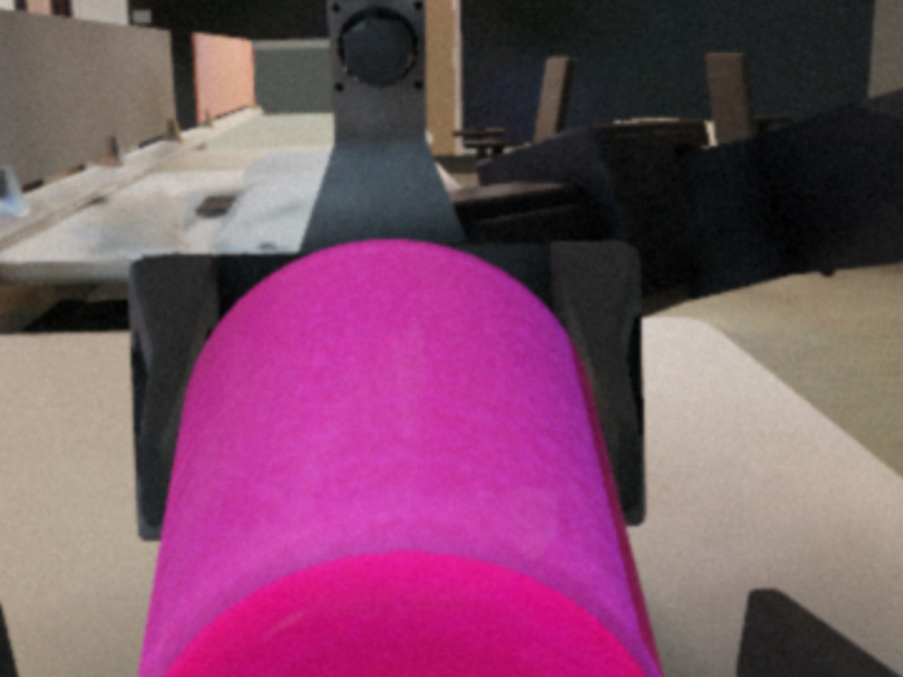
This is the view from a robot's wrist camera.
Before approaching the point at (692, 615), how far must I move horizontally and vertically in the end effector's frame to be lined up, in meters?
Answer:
0.156 m to the right and 0.275 m down
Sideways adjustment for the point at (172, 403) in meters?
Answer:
0.036 m to the left
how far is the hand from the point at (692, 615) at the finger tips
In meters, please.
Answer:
0.417 m
